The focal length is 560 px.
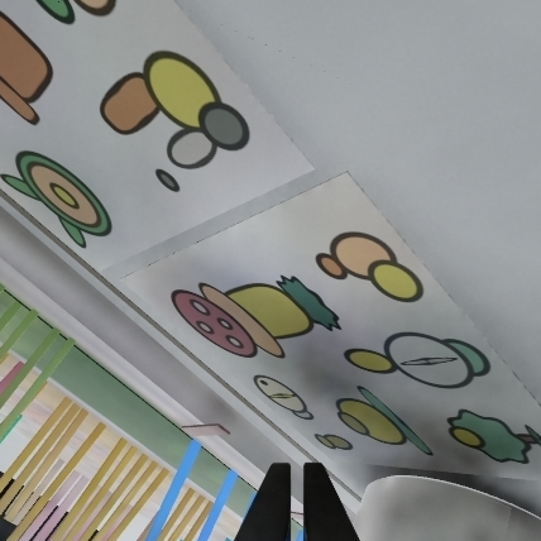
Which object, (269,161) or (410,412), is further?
(410,412)

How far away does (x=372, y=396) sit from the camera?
106 millimetres

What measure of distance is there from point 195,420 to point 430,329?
0.084 m

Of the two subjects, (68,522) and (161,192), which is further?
(68,522)

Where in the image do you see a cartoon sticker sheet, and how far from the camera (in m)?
(379, 340), 0.090 m

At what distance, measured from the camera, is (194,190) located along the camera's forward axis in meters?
0.083

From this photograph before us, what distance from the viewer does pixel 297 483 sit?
16.3cm

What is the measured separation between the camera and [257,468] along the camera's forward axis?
0.155 metres

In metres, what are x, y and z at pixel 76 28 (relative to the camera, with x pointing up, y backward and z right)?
(0.029, -0.069, -0.023)

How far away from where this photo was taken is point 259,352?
0.375 feet

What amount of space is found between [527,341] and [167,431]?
0.118m

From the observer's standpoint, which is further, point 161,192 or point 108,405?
point 108,405

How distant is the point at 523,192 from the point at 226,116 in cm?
3.6

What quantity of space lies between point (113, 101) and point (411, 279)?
47mm

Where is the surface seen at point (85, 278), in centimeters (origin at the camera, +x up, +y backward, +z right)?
(-0.2, -13.3, -4.3)

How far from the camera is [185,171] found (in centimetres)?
8.0

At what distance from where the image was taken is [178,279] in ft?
0.349

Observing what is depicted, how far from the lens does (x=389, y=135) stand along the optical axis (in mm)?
62
